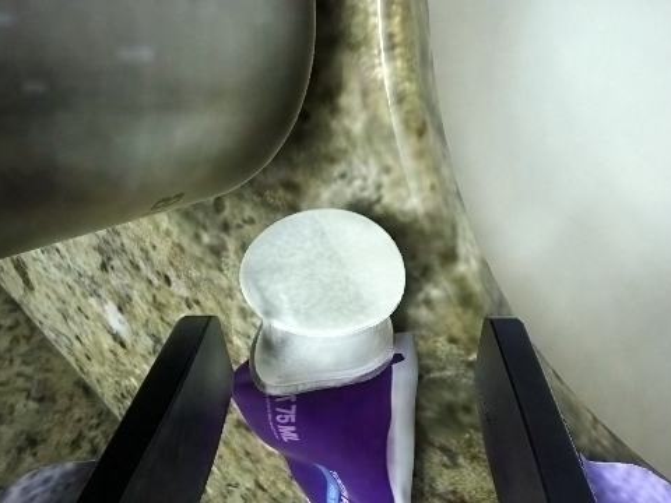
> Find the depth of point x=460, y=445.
117 mm
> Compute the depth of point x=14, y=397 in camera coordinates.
237 mm
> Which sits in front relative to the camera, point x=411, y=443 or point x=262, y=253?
point x=262, y=253
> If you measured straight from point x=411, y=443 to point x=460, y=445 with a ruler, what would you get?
15 mm
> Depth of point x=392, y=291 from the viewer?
75 mm
